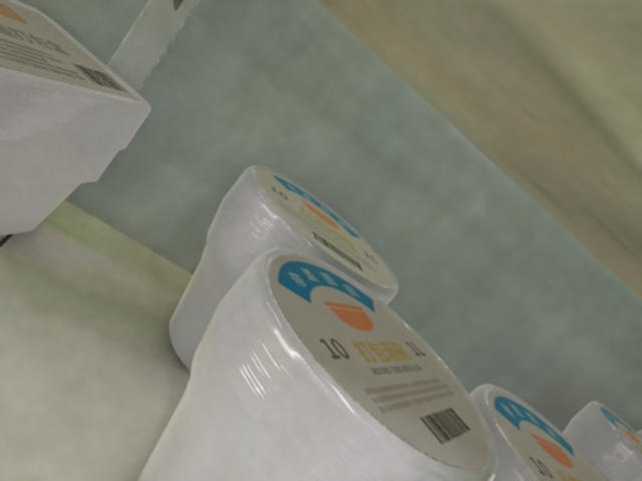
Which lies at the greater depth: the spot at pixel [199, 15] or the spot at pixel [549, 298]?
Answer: The spot at pixel [549, 298].
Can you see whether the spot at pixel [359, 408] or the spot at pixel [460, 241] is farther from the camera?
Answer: The spot at pixel [460, 241].
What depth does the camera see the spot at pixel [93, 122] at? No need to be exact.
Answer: 12 in.
